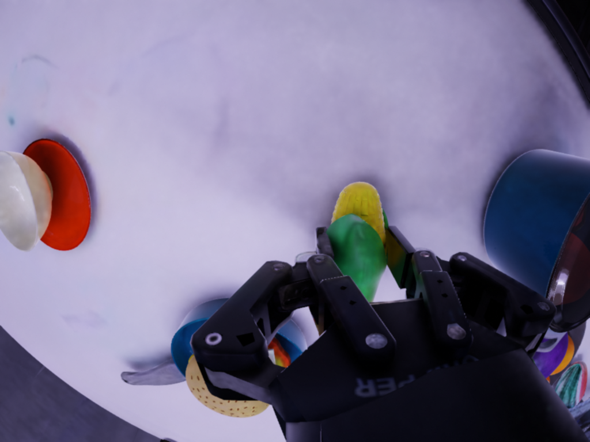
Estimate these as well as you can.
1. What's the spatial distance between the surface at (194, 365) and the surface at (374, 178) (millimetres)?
172
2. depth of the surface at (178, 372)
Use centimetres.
22
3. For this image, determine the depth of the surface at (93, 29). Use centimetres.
13
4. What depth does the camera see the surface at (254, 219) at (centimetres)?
18
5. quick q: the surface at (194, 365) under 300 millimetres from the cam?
yes
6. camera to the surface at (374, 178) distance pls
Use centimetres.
17
